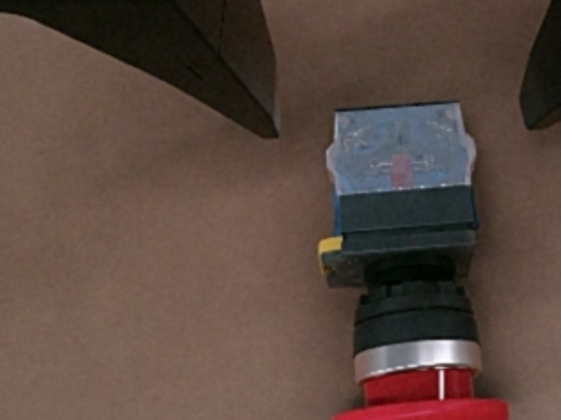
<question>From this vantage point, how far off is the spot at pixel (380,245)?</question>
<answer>14.4 centimetres</answer>
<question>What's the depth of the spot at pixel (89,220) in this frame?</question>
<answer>19.6 centimetres</answer>
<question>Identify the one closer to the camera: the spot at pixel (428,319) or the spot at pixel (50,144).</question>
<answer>the spot at pixel (428,319)</answer>
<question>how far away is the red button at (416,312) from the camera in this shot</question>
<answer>13.6 centimetres</answer>
